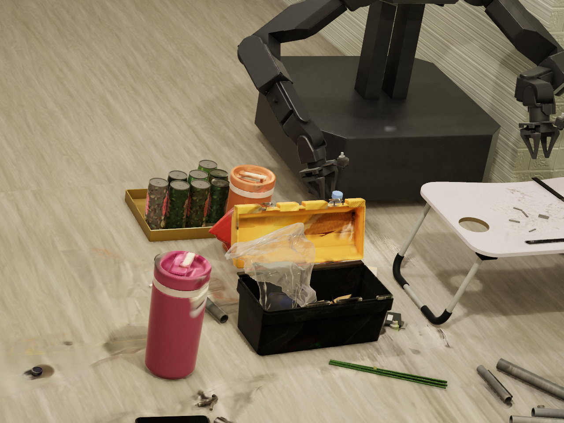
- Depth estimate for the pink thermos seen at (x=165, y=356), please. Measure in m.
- About 3.53 m from the camera.
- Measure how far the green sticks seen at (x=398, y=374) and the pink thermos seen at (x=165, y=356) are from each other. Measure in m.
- That's roughly 0.60 m.
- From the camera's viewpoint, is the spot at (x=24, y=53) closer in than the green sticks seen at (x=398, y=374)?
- No.
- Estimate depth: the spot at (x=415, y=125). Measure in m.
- I'd estimate 4.49 m.
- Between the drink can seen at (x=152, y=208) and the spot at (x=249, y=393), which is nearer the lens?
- That would be the spot at (x=249, y=393).
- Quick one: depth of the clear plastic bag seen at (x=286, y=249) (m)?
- 3.73 m, roughly.
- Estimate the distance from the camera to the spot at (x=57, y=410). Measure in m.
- About 3.40 m.
